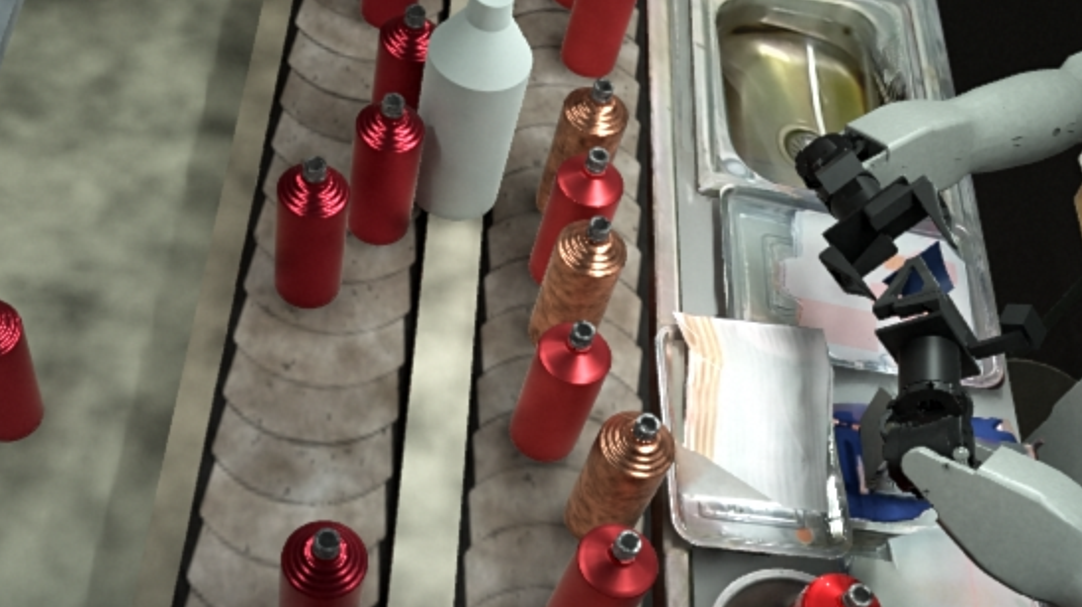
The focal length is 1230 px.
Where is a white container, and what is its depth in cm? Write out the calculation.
Position in the image: (469, 133)
Edges: (421, 90), (520, 107)
Size in the image = √((520 − 421)² + (107 − 90)²) = 100 px
Actual size ≈ 11.3 cm
Depth = focal length × actual size / size in the image = 1230 × 11.3 / 100 = 139.0 cm
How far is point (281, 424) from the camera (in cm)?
136.9
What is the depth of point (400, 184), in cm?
142.1
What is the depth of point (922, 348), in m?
1.184
